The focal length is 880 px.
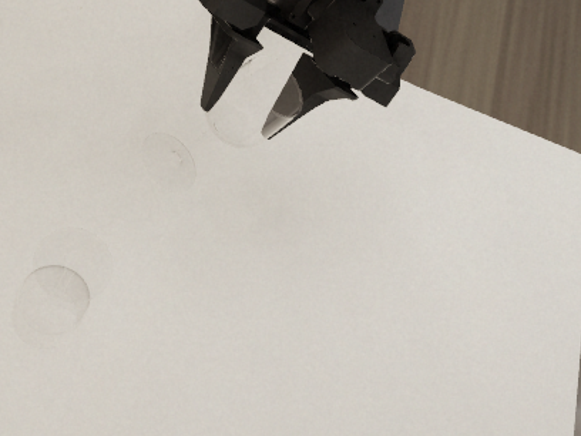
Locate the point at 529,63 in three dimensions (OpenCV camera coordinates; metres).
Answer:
(0.576, -0.374, 2.110)

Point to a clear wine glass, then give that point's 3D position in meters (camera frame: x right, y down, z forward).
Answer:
(238, 113), at (-0.038, -0.077, 0.643)

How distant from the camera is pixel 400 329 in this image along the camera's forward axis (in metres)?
0.837

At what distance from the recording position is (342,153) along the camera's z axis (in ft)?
2.914

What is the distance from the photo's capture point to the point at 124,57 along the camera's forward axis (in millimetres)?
831

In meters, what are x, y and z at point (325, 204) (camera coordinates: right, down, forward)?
(0.034, -0.014, 0.857)

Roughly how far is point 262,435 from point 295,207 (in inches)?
8.50

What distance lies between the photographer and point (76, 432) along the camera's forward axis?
0.689 metres

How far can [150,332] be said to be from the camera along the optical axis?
2.431 ft

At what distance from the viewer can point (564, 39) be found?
86.38 inches

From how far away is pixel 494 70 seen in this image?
6.742 feet

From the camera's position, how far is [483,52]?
2.064 meters

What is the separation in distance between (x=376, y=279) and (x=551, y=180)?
27.2 cm
